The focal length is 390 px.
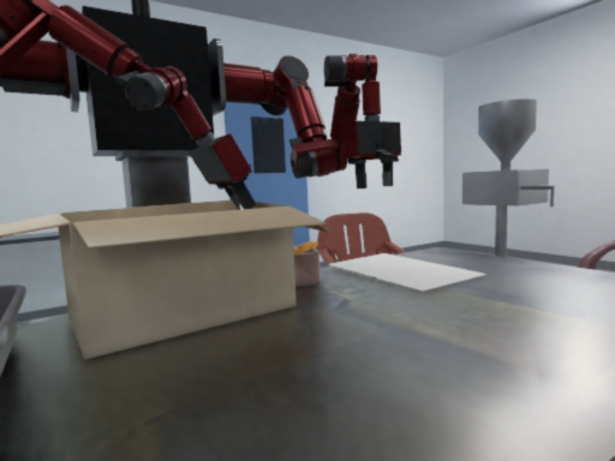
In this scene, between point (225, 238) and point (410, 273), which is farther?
point (410, 273)

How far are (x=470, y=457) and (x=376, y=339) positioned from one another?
10.62 inches

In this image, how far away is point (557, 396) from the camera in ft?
1.417

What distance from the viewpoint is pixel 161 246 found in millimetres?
628

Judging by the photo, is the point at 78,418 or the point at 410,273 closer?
the point at 78,418

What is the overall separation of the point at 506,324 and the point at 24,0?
961 millimetres

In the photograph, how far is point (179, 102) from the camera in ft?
2.432

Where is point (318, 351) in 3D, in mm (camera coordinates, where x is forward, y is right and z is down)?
(575, 17, 178)

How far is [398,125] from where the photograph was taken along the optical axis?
3.220 ft

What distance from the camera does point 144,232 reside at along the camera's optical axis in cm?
53.7

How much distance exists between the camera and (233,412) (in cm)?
42.9

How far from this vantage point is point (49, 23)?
655 mm

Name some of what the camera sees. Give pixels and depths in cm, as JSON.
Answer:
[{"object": "brown cardboard box", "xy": [207, 283], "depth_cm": 67.7}, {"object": "white flat sheet", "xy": [405, 268], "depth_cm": 105.8}]

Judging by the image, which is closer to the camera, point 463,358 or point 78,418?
point 78,418

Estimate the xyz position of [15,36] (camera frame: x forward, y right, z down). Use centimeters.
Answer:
(63.8, -47.7, -31.6)

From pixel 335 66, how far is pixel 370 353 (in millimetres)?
652

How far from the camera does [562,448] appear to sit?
0.351 metres

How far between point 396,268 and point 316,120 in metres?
0.468
